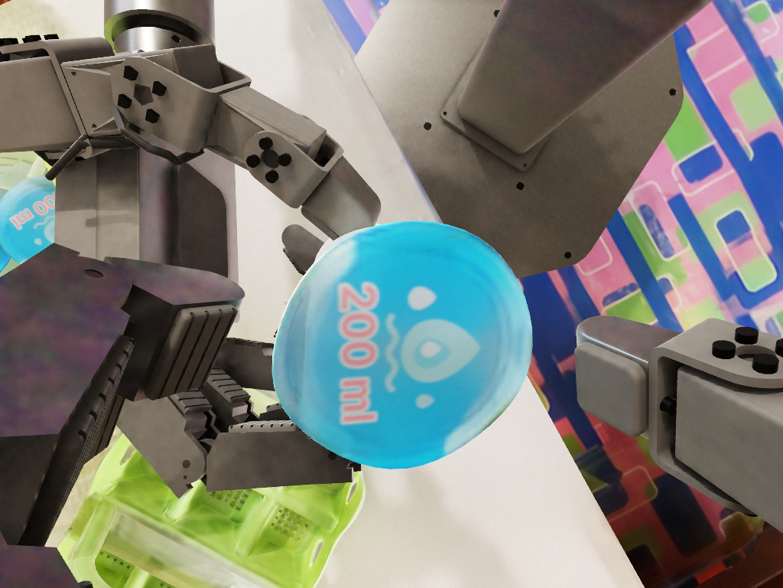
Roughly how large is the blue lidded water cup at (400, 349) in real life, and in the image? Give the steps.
Physical size ≈ 7.1 cm
Opposite edges: (334, 453), (474, 234)
Apparent size = √((474 − 334)² + (453 − 234)²) = 260 px
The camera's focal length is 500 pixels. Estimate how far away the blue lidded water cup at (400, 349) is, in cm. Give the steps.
Depth = focal length × physical size / apparent size = 500 × 7.1 / 260 = 13.7 cm
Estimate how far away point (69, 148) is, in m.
0.162
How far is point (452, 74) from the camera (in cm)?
83.3
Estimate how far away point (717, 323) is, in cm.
10.5
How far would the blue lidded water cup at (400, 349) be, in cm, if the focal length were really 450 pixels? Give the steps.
Depth = focal length × physical size / apparent size = 450 × 7.1 / 260 = 12.3 cm
